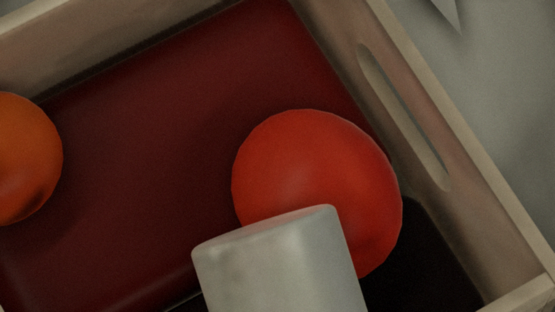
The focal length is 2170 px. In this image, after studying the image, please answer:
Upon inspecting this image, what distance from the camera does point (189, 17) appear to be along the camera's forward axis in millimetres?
614

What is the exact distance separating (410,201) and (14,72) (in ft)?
0.37

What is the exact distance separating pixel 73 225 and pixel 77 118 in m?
0.03

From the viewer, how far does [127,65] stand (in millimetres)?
598

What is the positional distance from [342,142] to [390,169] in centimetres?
1.5

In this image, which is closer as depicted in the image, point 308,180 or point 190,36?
point 308,180

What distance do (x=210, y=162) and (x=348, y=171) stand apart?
0.05 m

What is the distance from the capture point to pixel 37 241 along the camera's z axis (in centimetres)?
57.5

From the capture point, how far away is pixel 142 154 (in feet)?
1.93

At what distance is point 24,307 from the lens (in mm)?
569

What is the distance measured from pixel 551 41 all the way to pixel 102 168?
5.57 inches

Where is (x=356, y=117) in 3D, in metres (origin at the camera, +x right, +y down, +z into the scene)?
(0.022, -0.011, 0.597)

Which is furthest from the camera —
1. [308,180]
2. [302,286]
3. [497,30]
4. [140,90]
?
[497,30]

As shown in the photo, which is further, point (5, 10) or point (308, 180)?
point (5, 10)

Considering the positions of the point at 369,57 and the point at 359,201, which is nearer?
the point at 359,201

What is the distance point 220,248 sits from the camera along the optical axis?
1.696 feet

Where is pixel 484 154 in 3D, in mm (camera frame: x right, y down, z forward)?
(53, 0, 551)

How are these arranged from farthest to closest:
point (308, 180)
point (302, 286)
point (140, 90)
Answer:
point (140, 90)
point (308, 180)
point (302, 286)

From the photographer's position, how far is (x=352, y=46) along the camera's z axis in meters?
0.59

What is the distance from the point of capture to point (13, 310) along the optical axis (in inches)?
22.47

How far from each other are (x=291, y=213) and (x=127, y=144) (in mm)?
67

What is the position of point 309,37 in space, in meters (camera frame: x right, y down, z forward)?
(0.009, -0.033, 0.606)

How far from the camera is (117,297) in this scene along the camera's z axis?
22.49 inches
